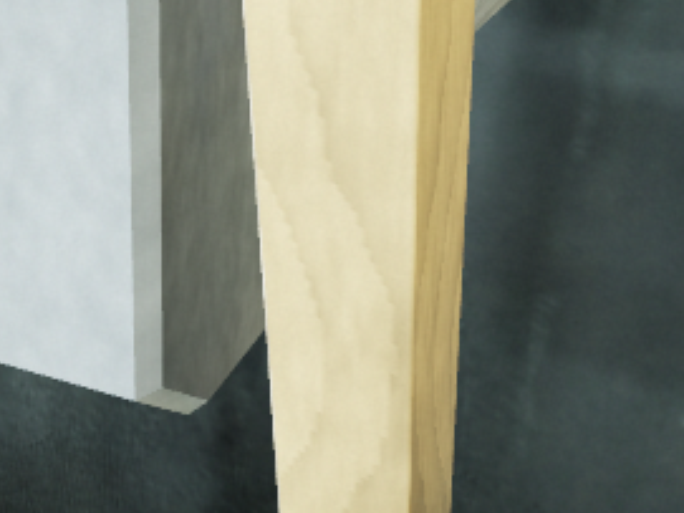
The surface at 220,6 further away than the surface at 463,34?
yes
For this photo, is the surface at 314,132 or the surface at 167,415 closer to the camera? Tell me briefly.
Closer: the surface at 314,132
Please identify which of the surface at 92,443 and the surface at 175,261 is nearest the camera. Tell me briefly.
The surface at 175,261.
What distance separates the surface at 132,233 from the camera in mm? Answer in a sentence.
It's 156 millimeters away.
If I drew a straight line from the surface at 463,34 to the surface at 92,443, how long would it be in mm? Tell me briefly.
299 millimeters
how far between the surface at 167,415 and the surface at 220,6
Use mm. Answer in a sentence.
It comes to 221 millimeters.
